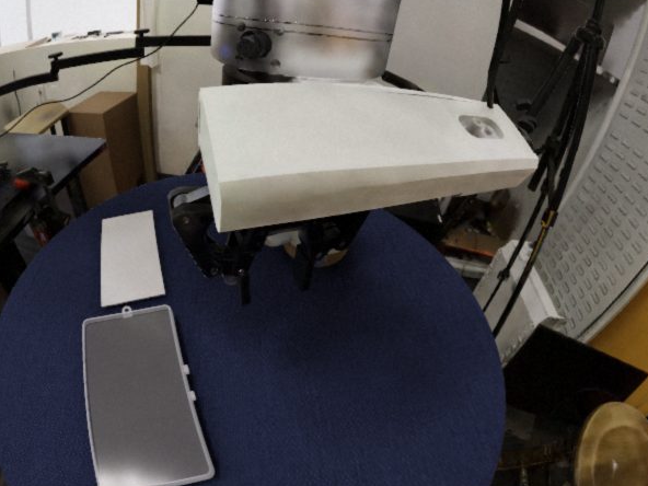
the point at (x=233, y=394) depth from viewpoint ... 270 mm
estimated depth of the stool at (x=615, y=446) ... 378 mm
front-most of the plastic case at (x=136, y=421), the point at (x=281, y=152) ... the point at (x=281, y=152)
depth diff the point at (x=481, y=95) - the point at (x=412, y=151) ... 863 mm
3D dist the white rectangular slab at (x=135, y=258) to the stool at (x=615, y=446) ... 878 mm
the point at (x=466, y=10) or the white rectangular slab at (x=135, y=258) nearer camera ... the white rectangular slab at (x=135, y=258)
